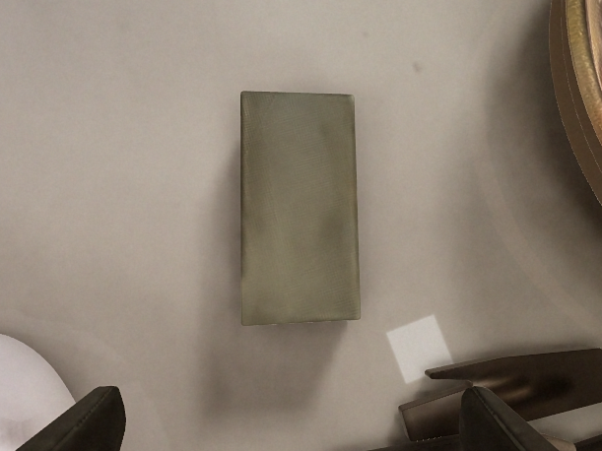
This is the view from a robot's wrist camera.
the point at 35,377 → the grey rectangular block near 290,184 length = 5.6 in.
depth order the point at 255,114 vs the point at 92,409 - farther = The point at 255,114.
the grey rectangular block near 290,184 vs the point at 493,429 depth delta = 3.7 in.
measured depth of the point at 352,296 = 6.6 in.
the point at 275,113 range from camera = 7.2 in.
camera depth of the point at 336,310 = 6.6 in.
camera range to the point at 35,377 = 6.9 in.
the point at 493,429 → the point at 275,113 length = 5.8 in.
